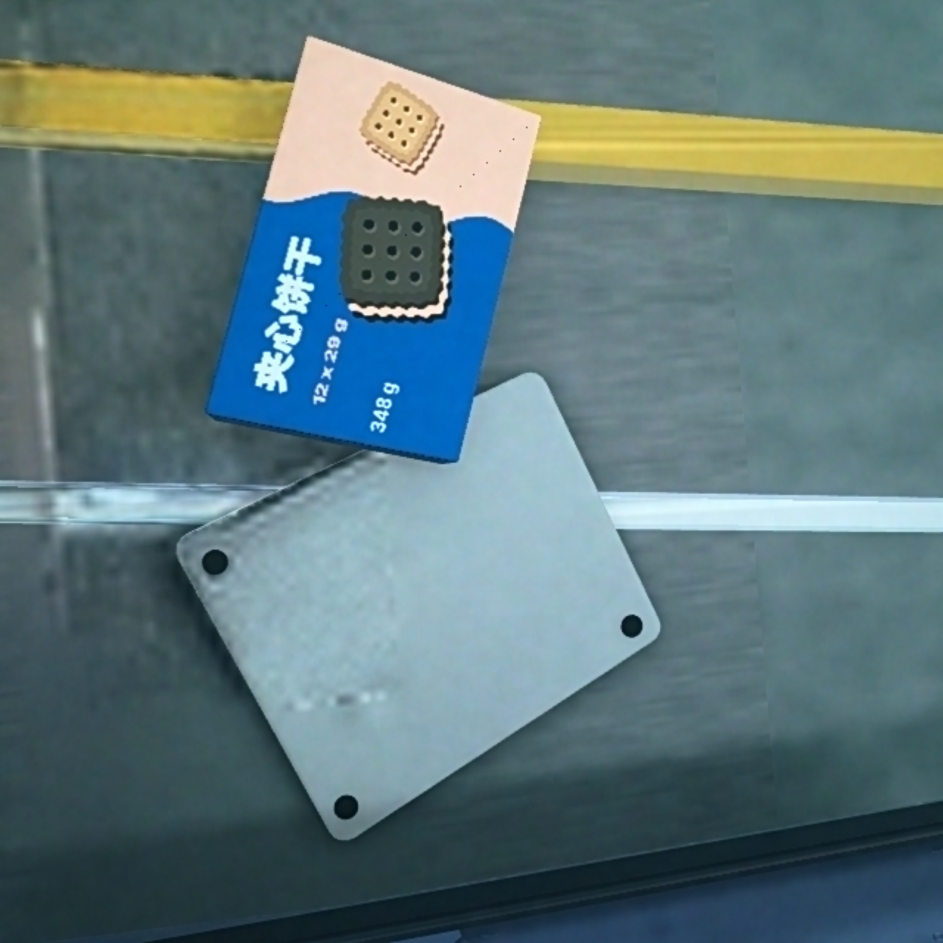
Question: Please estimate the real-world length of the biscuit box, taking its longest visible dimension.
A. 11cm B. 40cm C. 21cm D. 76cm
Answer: C. 21cm

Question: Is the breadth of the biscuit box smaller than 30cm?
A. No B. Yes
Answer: B. Yes

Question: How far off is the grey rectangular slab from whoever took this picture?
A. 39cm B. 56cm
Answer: B. 56cm

